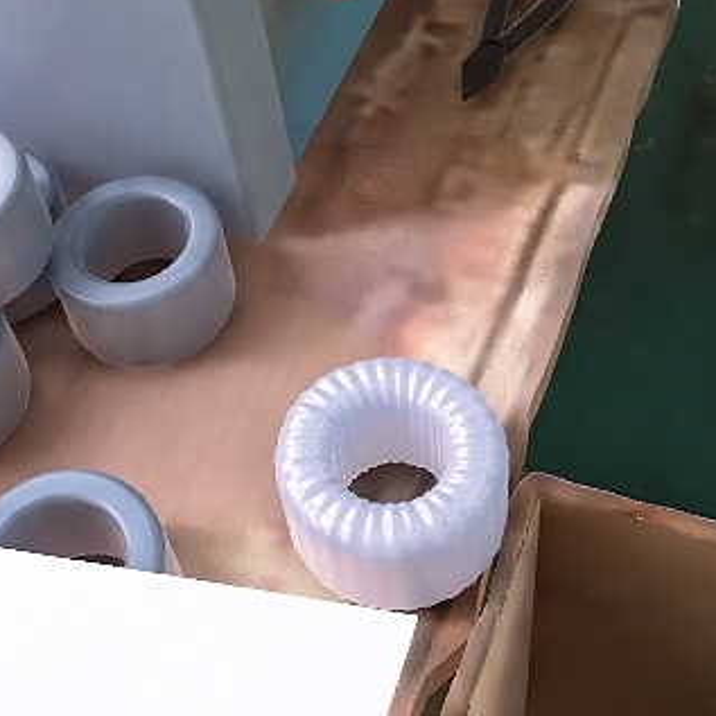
Operator: Would you mind estimating how wide the white ribbed ring at (448, 430) is? (in mm)
Robot: 62 mm
